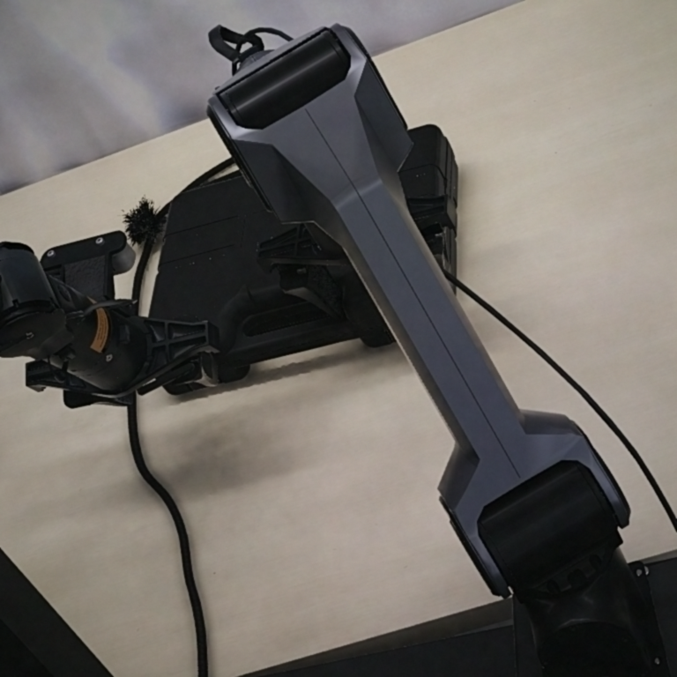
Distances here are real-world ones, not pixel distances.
range pixel (625, 610) to pixel (262, 469): 0.4 m
viewer distance to pixel (51, 643): 1.0 m
camera distance difference the black cord located at (202, 665) vs pixel (625, 610): 0.2 m
farther object (pixel (580, 132) | pixel (2, 178)): pixel (2, 178)
more distant of pixel (262, 469) / pixel (160, 101): pixel (160, 101)
estimated 3D distance, the black cord located at (202, 665) to pixel (51, 643): 0.3 m
